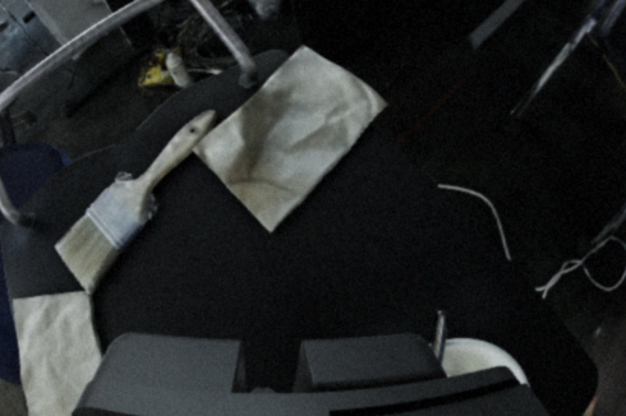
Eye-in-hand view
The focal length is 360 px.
Ignoring sideways offset, the paint brush at (111, 230) is ahead of the fingertips along the gripper's axis by 17 centimetres.
For the TCP to aim directly at the paint brush at (111, 230), the required in-plane correction is 14 centimetres left and 0 centimetres up.
The horizontal and vertical correction to target the wrinkled paper at (308, 101) is 4 centimetres right and 11 centimetres up.
The lateral offset of the surface at (38, 351) from the gripper fingertips is 22 centimetres left.
The gap between the jaw tips and the surface at (500, 320) is about 23 centimetres.
The gap between the jaw tips and the surface at (570, 392) is about 30 centimetres.
